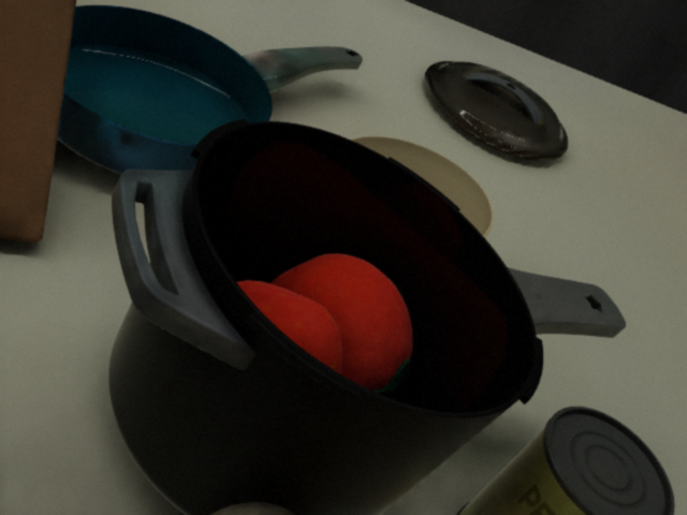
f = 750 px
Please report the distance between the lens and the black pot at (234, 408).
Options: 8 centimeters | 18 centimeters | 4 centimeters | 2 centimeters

18 centimeters

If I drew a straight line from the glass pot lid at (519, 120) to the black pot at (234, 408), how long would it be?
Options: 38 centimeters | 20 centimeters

38 centimeters

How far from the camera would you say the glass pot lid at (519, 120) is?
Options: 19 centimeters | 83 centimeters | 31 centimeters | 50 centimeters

50 centimeters

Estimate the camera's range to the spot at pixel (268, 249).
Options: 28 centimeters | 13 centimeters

28 centimeters

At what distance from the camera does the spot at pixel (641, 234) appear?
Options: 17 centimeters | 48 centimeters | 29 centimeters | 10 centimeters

48 centimeters

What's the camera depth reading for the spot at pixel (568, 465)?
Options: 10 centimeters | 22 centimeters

22 centimeters

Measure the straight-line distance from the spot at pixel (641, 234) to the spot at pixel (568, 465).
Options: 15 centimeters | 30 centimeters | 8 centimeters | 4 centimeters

30 centimeters

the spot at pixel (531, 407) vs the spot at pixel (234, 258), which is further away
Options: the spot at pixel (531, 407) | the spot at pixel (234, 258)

the spot at pixel (531, 407)

